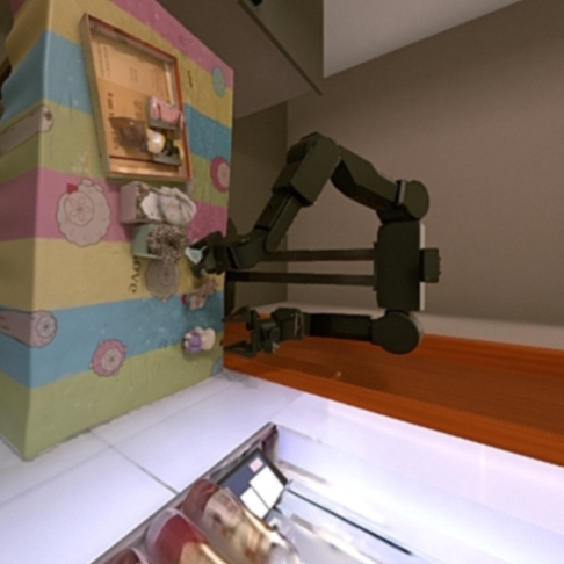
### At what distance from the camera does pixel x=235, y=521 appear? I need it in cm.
Around 41.8 centimeters.

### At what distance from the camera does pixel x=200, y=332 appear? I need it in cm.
Around 82.1 centimeters.

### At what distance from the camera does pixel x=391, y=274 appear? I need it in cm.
Around 95.2 centimeters.

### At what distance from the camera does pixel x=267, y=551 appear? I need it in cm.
Around 38.6 centimeters.

